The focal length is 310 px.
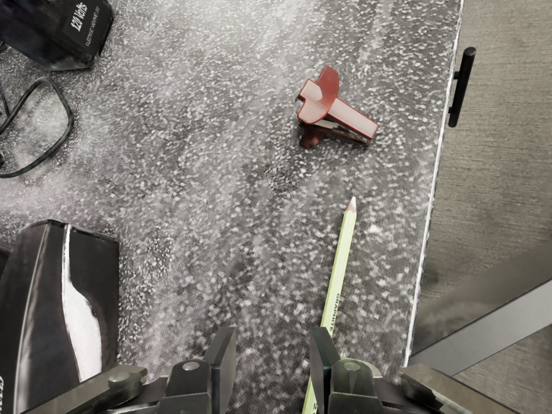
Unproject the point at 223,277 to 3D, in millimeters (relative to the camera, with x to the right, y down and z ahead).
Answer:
(-38, 50, 224)

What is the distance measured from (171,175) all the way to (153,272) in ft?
0.270

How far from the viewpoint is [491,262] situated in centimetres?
89.0

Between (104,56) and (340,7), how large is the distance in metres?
0.273

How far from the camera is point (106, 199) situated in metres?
0.294

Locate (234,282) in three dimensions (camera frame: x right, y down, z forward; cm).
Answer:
(-2.9, 5.3, 22.0)

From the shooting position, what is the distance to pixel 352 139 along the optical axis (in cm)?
21.0

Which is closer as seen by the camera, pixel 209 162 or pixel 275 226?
pixel 275 226

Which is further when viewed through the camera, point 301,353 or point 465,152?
point 465,152

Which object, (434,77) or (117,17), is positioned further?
(117,17)

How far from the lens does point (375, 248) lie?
0.190 m

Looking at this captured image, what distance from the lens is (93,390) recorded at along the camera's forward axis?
81 millimetres

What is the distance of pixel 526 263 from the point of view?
1.200ft

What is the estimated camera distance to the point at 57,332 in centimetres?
20.2

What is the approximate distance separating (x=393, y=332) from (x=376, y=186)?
86 millimetres

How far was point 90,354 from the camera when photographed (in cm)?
21.8

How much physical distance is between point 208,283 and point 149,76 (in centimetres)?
22.4
